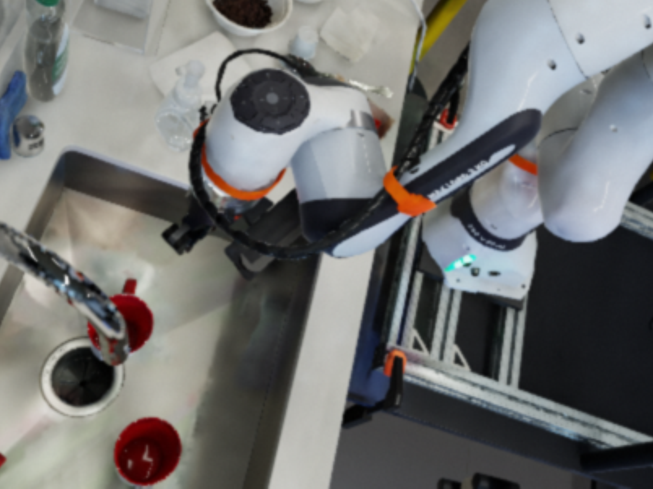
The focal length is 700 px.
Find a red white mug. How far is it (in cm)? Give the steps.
Position in the image: (147, 457)
Edges: (113, 453), (180, 453)
Span in pixels = 180 - 113 = 67 px
Actual span ≈ 9.1 cm
Distance from the camera = focal length · actual span / span in pixels = 700 · 9.1 / 67 = 95.1 cm
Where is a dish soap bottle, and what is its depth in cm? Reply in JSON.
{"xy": [38, 46], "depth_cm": 91.6}
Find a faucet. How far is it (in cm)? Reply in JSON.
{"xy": [98, 309], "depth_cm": 61.2}
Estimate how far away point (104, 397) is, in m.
1.060
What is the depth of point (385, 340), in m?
1.107
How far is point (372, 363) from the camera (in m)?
1.110
